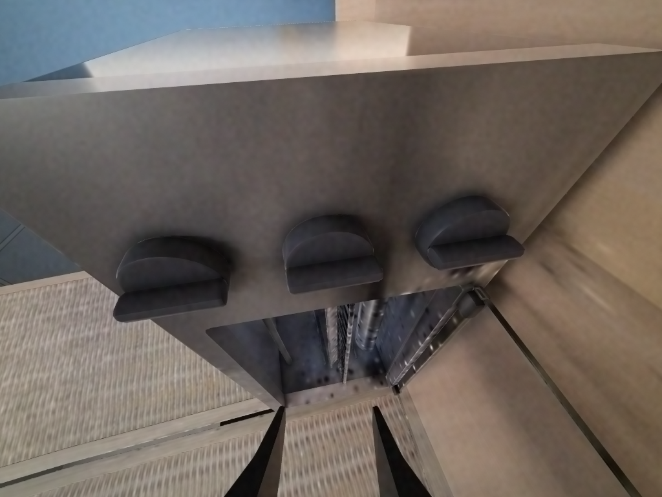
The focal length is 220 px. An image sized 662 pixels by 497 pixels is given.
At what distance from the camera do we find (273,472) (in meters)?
0.099

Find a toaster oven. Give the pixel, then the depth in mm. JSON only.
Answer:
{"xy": [349, 232], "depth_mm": 78}

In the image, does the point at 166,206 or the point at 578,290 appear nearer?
the point at 166,206

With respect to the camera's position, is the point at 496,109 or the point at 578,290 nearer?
the point at 496,109

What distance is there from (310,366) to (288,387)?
46mm

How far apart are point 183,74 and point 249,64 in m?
0.021

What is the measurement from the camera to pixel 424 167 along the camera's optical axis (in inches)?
2.96

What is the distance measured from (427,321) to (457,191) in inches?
5.58

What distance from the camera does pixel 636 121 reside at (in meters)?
0.086

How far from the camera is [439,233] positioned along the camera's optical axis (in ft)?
0.284

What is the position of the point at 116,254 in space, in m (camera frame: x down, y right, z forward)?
(0.002, -0.076, 0.080)

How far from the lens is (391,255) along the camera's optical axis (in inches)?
4.23

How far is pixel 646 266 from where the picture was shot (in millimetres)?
91

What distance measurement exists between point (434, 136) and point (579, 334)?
0.451 feet

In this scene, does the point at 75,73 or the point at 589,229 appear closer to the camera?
the point at 75,73

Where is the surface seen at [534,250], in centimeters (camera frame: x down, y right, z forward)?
(0.1, 12.1, 13.3)

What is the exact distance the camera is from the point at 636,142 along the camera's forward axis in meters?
0.087

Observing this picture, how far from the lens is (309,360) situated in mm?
386
